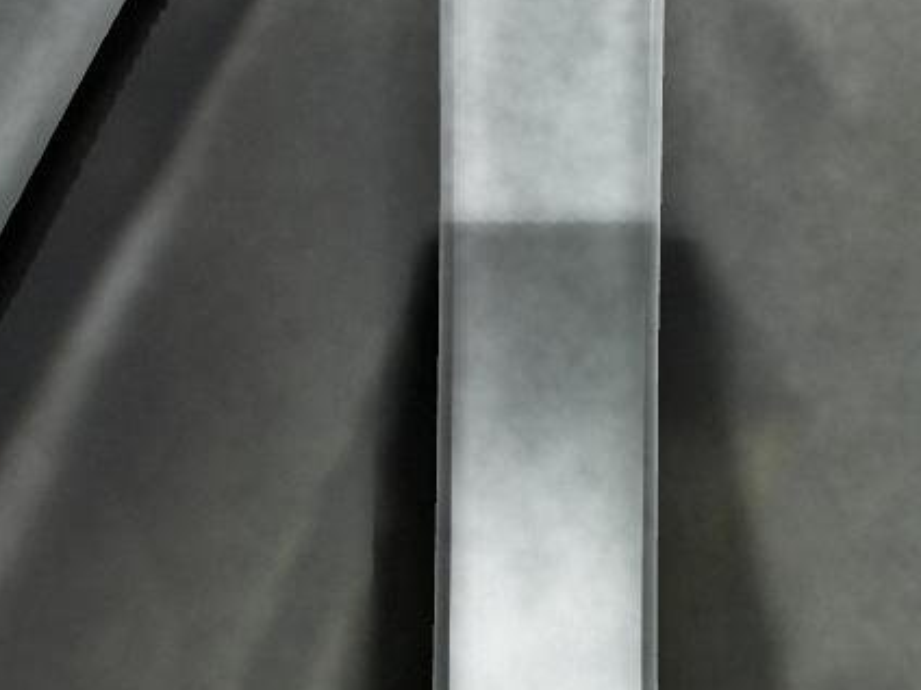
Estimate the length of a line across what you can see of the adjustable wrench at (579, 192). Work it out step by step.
True span ≈ 2.1 cm
Edge pixels: (440, 191), (660, 194)
Apparent span = √((660 − 440)² + (194 − 191)²) = 220 px
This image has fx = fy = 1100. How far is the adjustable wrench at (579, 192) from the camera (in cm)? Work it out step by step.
Depth = focal length × true span ÷ apparent span = 1100 × 2.1 ÷ 220 = 10.5 cm
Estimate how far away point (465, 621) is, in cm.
9.5
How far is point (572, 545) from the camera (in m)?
0.097
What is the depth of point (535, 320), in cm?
10.3
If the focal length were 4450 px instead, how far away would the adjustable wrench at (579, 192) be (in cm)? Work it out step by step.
Depth = focal length × true span ÷ apparent span = 4450 × 2.1 ÷ 220 = 42.5 cm
